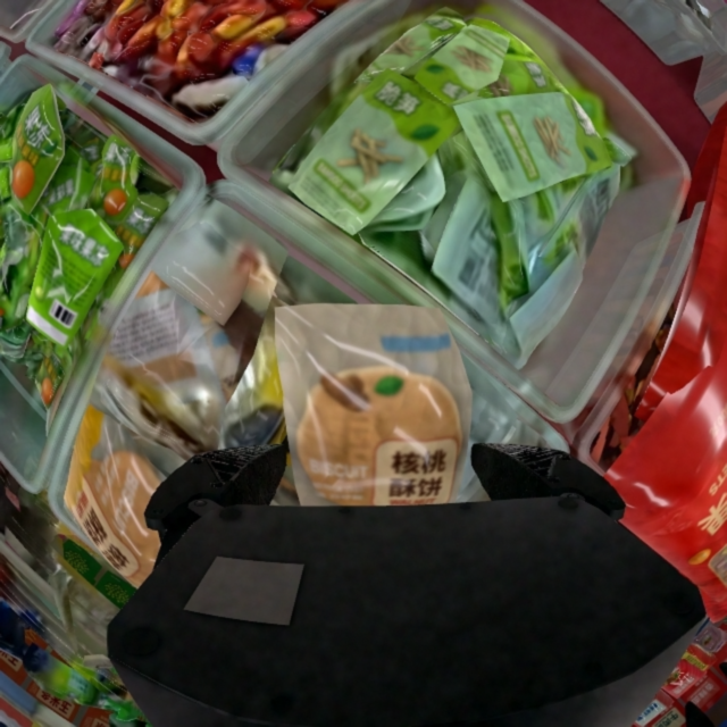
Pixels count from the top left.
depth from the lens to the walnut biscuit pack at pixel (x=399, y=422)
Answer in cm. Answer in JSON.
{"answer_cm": 16.4}
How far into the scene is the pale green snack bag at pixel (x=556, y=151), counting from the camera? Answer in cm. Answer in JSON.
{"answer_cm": 22.4}
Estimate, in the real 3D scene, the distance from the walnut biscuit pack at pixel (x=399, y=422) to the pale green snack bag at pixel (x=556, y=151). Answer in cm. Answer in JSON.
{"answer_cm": 24.5}
